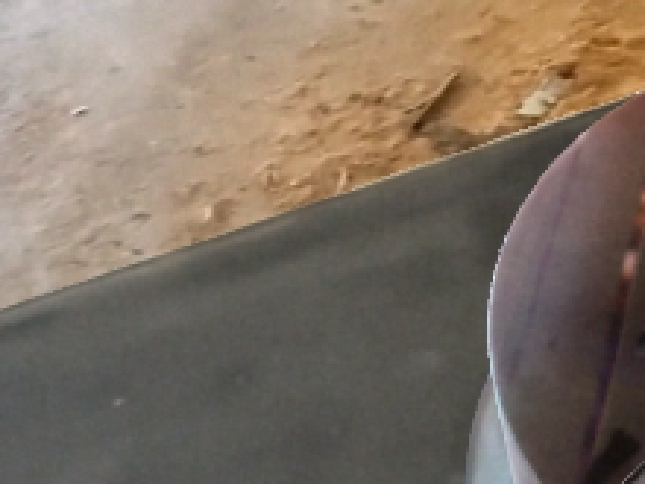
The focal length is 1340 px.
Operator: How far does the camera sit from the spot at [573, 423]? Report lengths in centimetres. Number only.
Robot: 27.1
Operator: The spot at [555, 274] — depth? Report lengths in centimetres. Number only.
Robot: 30.0
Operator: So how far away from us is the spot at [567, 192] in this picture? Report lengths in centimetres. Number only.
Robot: 31.8
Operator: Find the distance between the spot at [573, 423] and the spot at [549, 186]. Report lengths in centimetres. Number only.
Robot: 7.1
